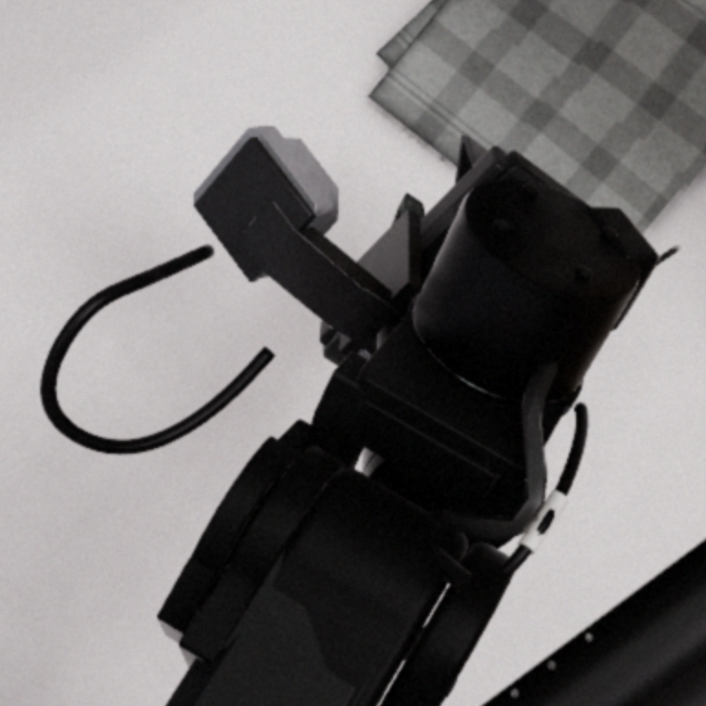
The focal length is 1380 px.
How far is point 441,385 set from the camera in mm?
426

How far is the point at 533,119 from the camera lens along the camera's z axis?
69.6cm

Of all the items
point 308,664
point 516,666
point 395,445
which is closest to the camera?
point 308,664

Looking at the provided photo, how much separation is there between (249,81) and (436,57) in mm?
97

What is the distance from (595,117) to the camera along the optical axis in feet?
2.278

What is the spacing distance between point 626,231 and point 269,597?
0.161 metres

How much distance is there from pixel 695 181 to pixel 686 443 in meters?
0.133

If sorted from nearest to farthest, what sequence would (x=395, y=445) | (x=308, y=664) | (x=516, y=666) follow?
(x=308, y=664), (x=395, y=445), (x=516, y=666)

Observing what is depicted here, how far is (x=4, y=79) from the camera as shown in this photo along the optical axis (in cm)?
72.3

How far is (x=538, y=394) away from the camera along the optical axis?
1.357 feet

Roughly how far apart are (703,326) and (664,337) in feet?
0.066

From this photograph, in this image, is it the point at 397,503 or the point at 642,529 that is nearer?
the point at 397,503

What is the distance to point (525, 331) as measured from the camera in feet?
1.346

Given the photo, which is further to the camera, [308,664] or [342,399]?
[342,399]

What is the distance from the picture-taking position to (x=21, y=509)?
0.704 metres

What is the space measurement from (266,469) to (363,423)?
39 mm

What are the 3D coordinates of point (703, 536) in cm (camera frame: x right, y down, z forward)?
(17.5, 9.2, 68.4)

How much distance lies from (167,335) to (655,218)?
25.6cm

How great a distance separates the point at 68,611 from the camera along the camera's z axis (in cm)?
69.9

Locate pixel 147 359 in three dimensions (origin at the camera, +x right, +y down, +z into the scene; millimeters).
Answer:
(-105, 3, 707)

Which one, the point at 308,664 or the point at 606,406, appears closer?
the point at 308,664

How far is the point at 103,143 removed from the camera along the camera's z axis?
0.717 metres

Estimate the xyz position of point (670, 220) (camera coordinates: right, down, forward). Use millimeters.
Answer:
(161, -67, 698)
